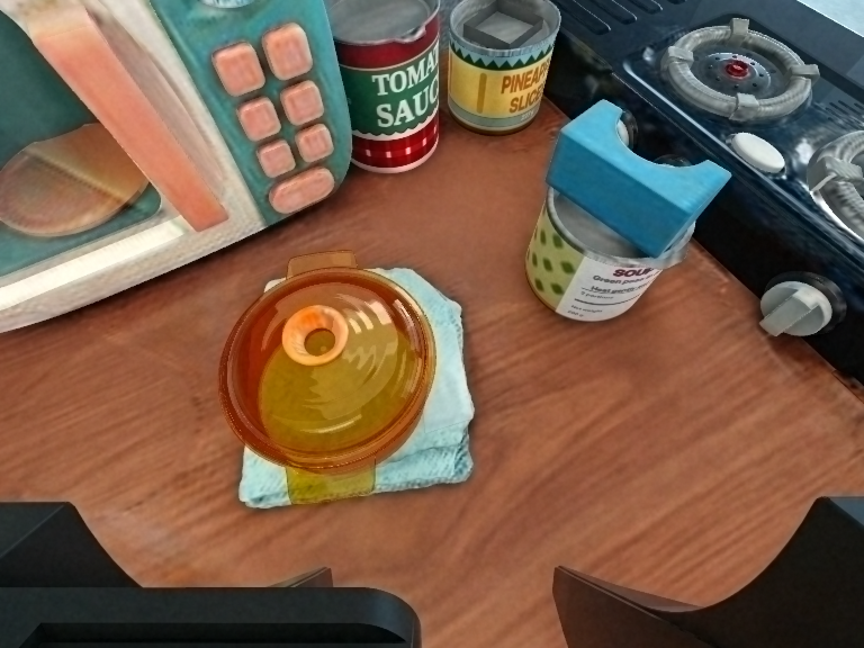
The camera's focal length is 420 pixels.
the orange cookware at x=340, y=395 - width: 8.8 centimeters
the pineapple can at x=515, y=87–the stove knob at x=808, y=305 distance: 19.8 centimeters
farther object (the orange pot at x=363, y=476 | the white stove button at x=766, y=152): the white stove button
